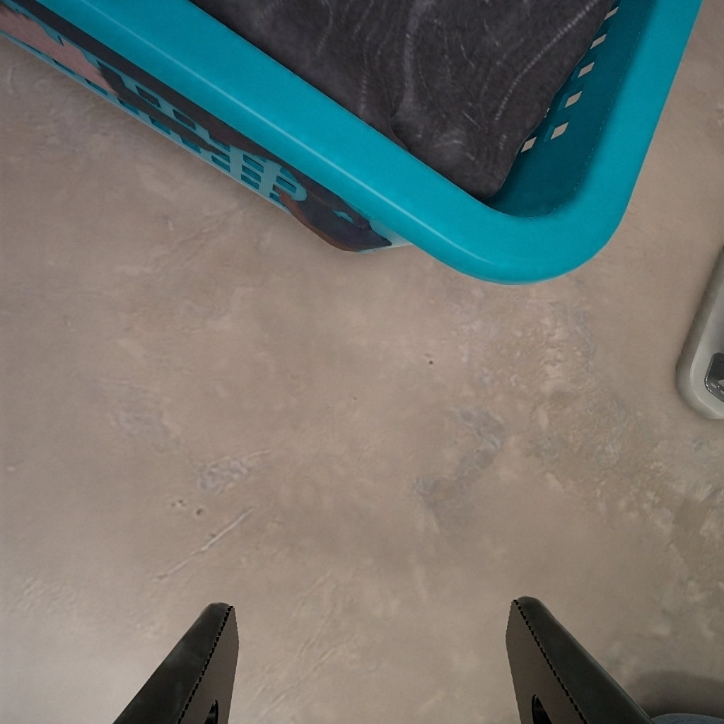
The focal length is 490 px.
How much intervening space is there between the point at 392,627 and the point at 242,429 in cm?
10.2

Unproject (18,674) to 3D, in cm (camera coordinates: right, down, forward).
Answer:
(-11.3, 10.3, 16.2)

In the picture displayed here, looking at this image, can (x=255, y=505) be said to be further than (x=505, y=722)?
No

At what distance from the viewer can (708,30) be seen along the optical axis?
1.035ft

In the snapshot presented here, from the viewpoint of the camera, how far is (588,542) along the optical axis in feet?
0.777

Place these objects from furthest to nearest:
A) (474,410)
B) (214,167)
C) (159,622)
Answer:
(474,410), (214,167), (159,622)

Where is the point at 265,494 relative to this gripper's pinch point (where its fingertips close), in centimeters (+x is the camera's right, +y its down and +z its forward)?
(-4.0, 0.2, 10.0)

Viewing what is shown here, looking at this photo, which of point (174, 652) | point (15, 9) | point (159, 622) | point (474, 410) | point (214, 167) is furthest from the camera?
point (474, 410)

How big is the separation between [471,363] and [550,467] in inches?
2.50

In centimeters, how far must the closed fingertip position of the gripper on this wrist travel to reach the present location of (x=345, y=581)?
11.3

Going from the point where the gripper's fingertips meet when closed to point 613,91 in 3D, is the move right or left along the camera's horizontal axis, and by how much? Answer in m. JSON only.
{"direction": "right", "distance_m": 0.068}

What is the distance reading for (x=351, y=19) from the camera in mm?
117

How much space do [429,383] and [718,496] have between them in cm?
18.0

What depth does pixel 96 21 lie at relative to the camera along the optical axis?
0.309 ft

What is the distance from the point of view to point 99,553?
174mm

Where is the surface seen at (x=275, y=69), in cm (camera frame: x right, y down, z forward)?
(-1.8, -6.0, 10.2)

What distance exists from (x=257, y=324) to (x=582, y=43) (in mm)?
144

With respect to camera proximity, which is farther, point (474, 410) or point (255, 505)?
point (474, 410)

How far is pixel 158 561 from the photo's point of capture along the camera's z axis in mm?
179

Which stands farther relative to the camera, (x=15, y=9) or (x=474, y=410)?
(x=474, y=410)

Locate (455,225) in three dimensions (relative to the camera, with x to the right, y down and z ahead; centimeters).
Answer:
(2.1, -3.1, 11.1)

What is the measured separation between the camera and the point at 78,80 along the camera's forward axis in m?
0.182

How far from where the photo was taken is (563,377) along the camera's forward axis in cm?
24.5

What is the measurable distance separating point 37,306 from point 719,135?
14.99 inches

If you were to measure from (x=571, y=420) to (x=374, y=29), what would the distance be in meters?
0.193

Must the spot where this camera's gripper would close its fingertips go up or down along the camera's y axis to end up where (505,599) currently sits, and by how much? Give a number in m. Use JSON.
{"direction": "down", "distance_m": 0.056}

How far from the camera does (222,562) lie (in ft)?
0.609
